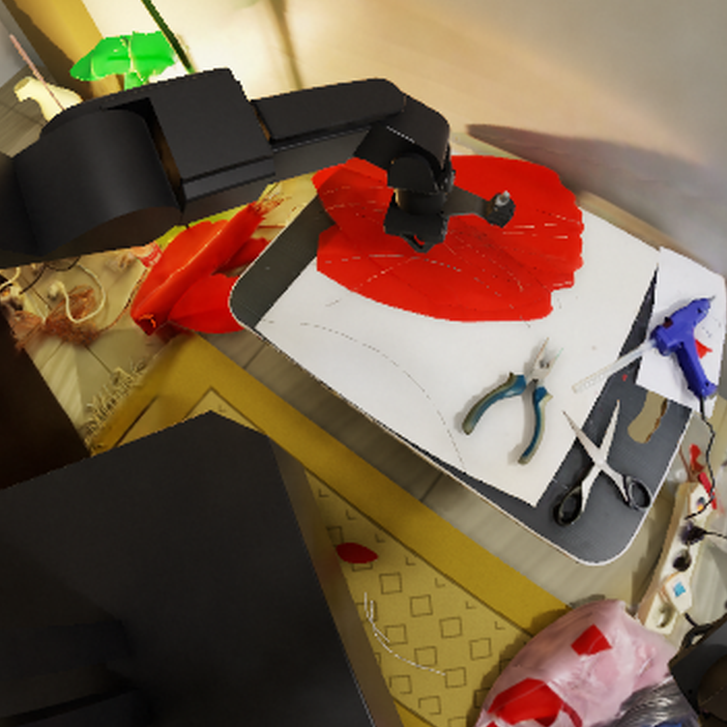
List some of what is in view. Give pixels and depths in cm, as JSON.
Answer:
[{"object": "pink plastic bag", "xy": [554, 715], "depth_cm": 58.5}, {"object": "white power strip", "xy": [690, 496], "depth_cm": 67.3}, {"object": "white board", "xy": [593, 330], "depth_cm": 58.7}]

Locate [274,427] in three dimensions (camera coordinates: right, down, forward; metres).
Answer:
(-0.152, 0.112, 0.851)

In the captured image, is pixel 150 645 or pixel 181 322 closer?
pixel 150 645

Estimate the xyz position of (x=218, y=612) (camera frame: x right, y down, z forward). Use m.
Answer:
(-0.163, 0.299, 0.529)

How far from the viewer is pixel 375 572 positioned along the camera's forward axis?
74.5 cm

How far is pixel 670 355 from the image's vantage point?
0.567m

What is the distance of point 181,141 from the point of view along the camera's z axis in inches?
12.57

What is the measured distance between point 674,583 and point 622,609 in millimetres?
90

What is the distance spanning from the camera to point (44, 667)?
1.170 ft

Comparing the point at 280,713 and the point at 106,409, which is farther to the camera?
the point at 106,409

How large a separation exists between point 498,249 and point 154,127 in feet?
1.481

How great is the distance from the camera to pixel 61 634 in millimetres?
407

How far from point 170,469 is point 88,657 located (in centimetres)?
26.5

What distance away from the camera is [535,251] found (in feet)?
2.062

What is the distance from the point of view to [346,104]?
390 millimetres

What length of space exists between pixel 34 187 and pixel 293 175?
0.742 feet

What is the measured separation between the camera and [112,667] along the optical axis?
505 millimetres
